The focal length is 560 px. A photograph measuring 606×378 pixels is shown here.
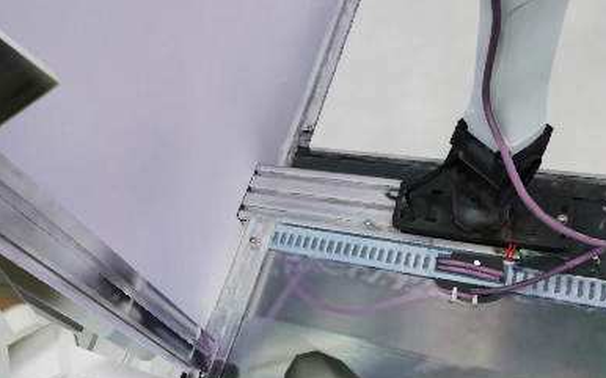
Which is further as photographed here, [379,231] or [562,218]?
[379,231]

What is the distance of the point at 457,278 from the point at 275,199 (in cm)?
26.7

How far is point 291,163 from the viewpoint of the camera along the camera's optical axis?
830 mm

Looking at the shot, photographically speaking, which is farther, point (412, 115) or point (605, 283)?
point (412, 115)

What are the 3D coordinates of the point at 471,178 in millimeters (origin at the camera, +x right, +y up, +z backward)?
(183, 11, -622)

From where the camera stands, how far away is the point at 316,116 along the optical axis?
87.0 centimetres

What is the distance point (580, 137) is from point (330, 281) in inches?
14.24

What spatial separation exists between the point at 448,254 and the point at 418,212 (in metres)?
0.063

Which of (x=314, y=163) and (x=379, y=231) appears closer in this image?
(x=379, y=231)

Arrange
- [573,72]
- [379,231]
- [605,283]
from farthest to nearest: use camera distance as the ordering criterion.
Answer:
1. [573,72]
2. [379,231]
3. [605,283]

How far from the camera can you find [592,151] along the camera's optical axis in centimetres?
71.3

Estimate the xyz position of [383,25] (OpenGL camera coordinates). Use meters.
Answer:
(0.127, 0.257, -0.920)

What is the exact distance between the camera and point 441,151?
765mm

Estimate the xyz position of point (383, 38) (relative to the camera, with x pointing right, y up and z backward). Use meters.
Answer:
(0.125, 0.234, -0.905)

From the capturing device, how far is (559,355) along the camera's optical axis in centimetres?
58.8

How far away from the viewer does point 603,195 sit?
0.691 meters

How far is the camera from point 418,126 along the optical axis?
79.7cm

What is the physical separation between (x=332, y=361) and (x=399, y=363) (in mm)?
413

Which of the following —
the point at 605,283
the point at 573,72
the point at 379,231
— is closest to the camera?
the point at 605,283

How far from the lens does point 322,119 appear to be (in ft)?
2.774

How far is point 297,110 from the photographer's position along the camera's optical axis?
3.005 feet

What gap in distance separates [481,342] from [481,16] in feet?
1.130

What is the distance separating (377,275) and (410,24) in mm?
431
